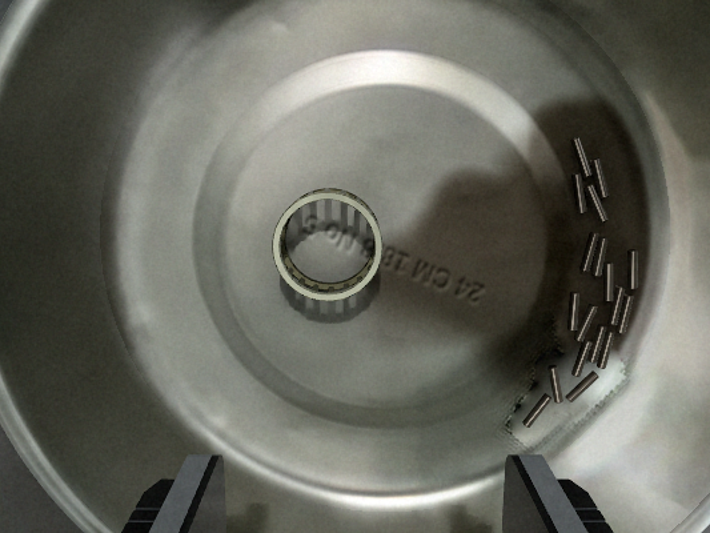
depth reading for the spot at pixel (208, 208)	223 millimeters
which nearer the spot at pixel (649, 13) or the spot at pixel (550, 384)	the spot at pixel (649, 13)
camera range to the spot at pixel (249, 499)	231 millimeters
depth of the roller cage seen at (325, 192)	201 millimeters
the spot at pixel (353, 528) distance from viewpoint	234 millimeters
